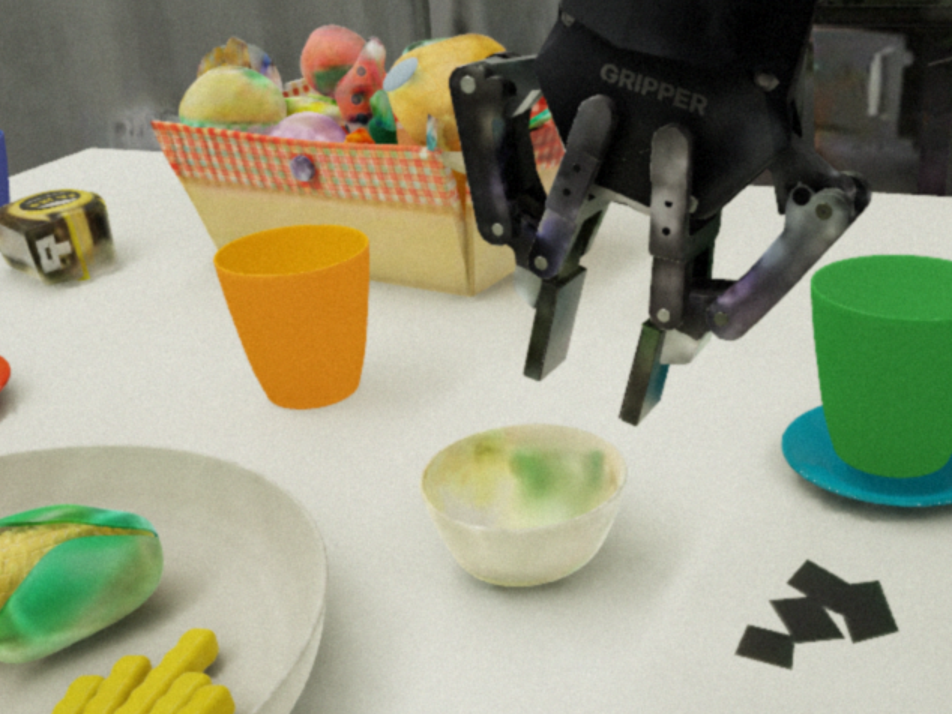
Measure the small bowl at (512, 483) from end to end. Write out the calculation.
Actual span ≈ 7.7 cm
Edges: (438, 532), (627, 469)
Span in pixels = √((627 - 438)² + (532 - 469)²) = 199 px
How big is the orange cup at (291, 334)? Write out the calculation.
Actual span ≈ 10.0 cm
Edges: (291, 226), (291, 409)
Span in pixels = 409 - 226 = 183 px
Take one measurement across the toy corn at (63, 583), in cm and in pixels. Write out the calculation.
Actual span ≈ 5.2 cm
Edges: (63, 504), (63, 647)
Span in pixels = 647 - 504 = 143 px
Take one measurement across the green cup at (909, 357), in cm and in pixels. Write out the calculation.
Actual span ≈ 9.9 cm
Edges: (909, 255), (909, 477)
Span in pixels = 477 - 255 = 222 px
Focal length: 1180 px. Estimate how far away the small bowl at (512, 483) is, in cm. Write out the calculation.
Depth = focal length · actual span / span in pixels = 1180 · 7.7 / 199 = 45.7 cm
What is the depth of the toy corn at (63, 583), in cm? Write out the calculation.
Depth = focal length · actual span / span in pixels = 1180 · 5.2 / 143 = 42.9 cm
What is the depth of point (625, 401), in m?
0.395
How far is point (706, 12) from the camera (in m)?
0.313
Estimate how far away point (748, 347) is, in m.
0.649
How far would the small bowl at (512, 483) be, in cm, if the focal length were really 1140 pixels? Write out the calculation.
Depth = focal length · actual span / span in pixels = 1140 · 7.7 / 199 = 44.1 cm
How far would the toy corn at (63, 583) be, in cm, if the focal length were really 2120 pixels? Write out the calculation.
Depth = focal length · actual span / span in pixels = 2120 · 5.2 / 143 = 77.1 cm
